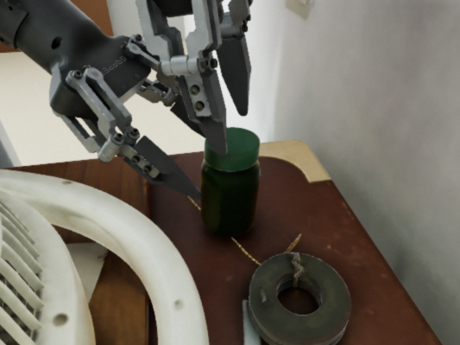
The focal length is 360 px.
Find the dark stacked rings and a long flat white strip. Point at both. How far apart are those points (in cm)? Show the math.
Dark stacked rings: at (304, 329), depth ≈ 22.1 cm
Long flat white strip: at (254, 336), depth ≈ 23.3 cm
Gap in the image plane ≈ 3.2 cm
Depth gap = 23.3 - 22.1 = 1.2 cm
Total distance = √(gap in the image plane² + depth gap²) = √(3.2² + 1.2²) = 3.4 cm
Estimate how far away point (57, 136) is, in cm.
176.6
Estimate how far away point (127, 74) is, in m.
0.263
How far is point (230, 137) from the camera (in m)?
0.268
